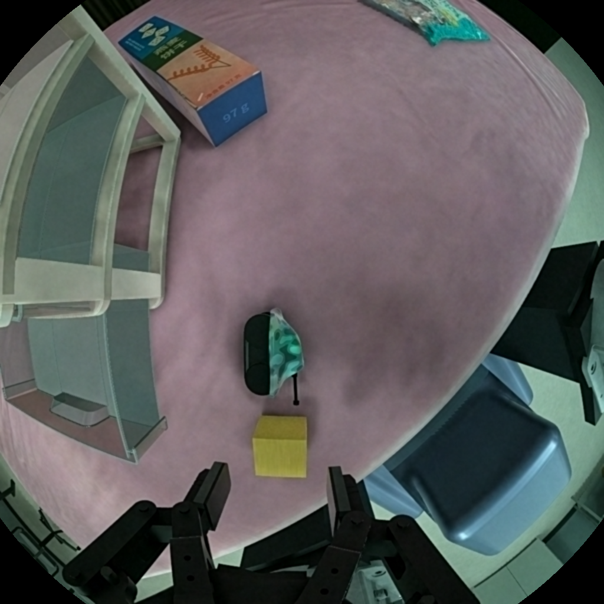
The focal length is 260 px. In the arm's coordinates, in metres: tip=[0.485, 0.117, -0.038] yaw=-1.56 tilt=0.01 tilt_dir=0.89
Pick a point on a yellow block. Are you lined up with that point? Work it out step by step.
Yellow block: at (282, 447)
Where the gripper would land: (280, 455)
Error right in the image ≈ 0.002 m
Error up in the image ≈ 0.006 m
Image right, in the arm's axes = (cos(yaw), sin(yaw)) = (cos(-1.56), sin(-1.56)) = (0.011, -1.000)
Image up, in the arm's axes = (-sin(yaw), cos(yaw)) = (1.000, 0.011)
Move = error right · image right + error up · image up = 0.002 · (0.011, -1.000) + 0.006 · (1.000, 0.011) = (0.006, -0.002) m
Target = tip + move = (0.485, 0.117) + (0.006, -0.002) = (0.491, 0.115) m
Length of the move = √(0.006² + (-0.002)²) = 0.006 m
Lined up (within 0.02 m)? 0.006 < 0.02, so yes
